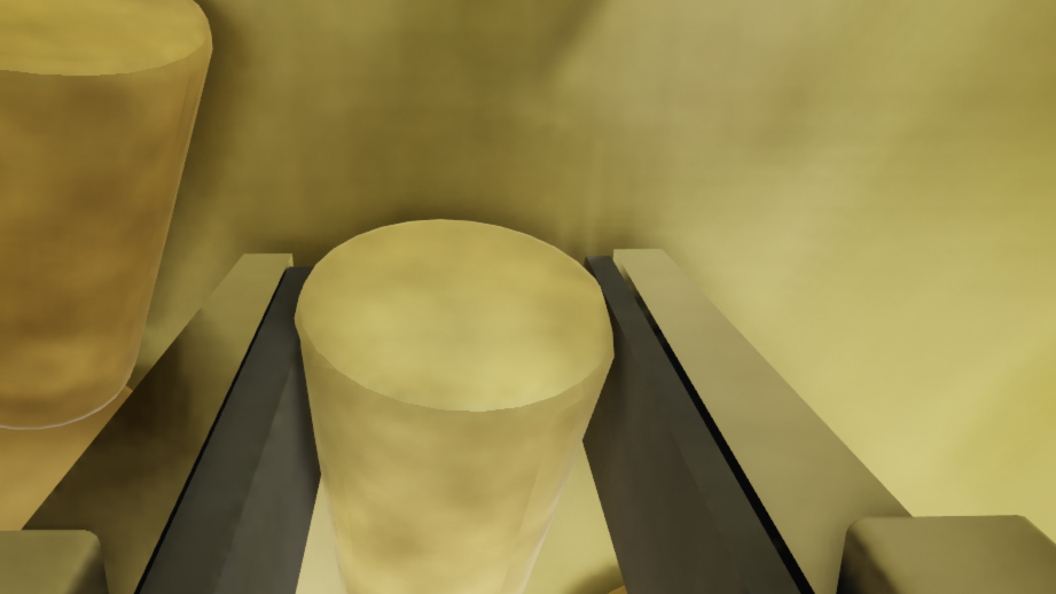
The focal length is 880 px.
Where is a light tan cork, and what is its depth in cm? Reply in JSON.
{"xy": [456, 462], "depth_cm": 5.6}
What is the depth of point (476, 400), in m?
0.05
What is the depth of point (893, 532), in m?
0.03
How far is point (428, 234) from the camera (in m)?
0.07
